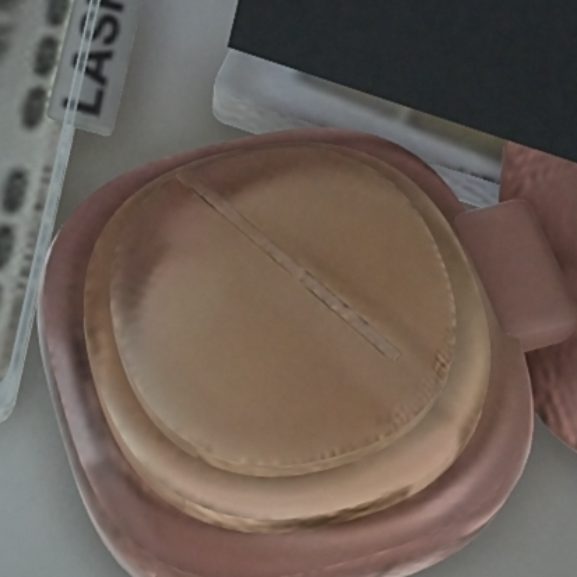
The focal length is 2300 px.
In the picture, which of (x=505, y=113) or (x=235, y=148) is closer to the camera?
(x=505, y=113)

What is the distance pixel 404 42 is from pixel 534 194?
102 millimetres

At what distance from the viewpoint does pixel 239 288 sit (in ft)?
1.059

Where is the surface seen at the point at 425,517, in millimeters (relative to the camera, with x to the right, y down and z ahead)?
(19, 32, 322)

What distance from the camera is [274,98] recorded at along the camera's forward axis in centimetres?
36.6

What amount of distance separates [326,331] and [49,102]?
0.235 ft

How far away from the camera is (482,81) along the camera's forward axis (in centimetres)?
25.4

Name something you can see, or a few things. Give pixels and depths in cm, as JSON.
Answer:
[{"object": "pink cushion compact", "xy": [259, 352], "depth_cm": 31.8}]

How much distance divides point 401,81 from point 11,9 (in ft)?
0.438

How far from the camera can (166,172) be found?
348 mm

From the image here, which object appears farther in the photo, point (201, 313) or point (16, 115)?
point (16, 115)

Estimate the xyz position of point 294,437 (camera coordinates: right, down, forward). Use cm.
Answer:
(0.1, 2.0, 31.2)

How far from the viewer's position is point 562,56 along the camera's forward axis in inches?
9.84

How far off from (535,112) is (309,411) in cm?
7.4

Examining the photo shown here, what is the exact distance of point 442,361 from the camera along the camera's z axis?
322 millimetres

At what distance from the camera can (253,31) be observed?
25.8 centimetres

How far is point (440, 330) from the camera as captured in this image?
32.4 centimetres

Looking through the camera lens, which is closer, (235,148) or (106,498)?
(106,498)
